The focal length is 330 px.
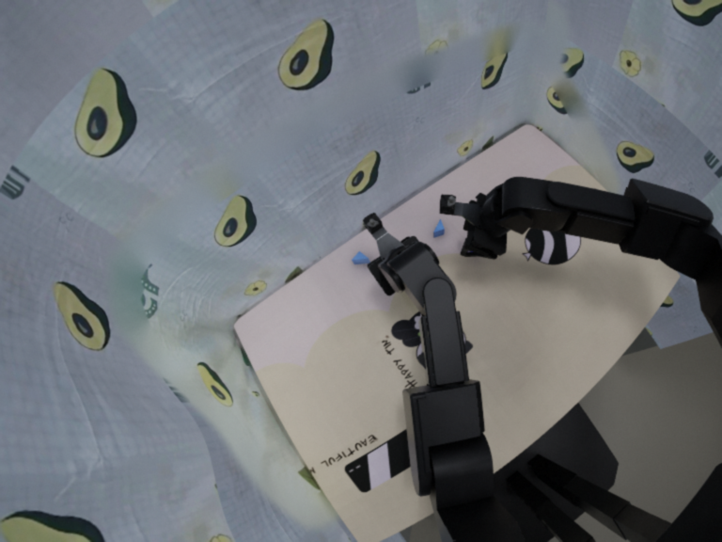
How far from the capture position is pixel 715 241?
0.290 meters

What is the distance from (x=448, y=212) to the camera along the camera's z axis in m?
0.527

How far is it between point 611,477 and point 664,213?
108.3 centimetres

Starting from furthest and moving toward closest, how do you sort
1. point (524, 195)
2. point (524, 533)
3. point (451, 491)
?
point (524, 533), point (524, 195), point (451, 491)

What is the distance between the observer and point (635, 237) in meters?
0.374

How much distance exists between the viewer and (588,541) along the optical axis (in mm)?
344

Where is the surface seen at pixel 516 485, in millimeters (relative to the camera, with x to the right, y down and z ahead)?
(490, 674, 801)

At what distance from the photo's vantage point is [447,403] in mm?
404

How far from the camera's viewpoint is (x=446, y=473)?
373 mm

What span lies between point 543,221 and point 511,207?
0.201 feet

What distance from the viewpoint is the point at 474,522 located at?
0.309m

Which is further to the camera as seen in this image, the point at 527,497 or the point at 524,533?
the point at 524,533

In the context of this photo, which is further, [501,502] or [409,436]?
[501,502]

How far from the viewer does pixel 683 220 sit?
317 mm

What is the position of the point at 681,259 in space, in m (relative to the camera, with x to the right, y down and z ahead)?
(0.515, -0.019, 0.350)

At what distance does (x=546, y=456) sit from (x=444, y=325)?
91.8cm

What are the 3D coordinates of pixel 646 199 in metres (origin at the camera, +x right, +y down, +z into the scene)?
(0.410, -0.102, 0.339)

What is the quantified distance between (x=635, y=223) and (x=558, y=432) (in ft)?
2.937

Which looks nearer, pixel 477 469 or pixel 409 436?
pixel 477 469

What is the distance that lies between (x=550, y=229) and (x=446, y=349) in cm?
25.3

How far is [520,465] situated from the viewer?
0.912m

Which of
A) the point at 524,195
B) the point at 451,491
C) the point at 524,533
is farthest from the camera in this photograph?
the point at 524,533

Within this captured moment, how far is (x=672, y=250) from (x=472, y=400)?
410 millimetres
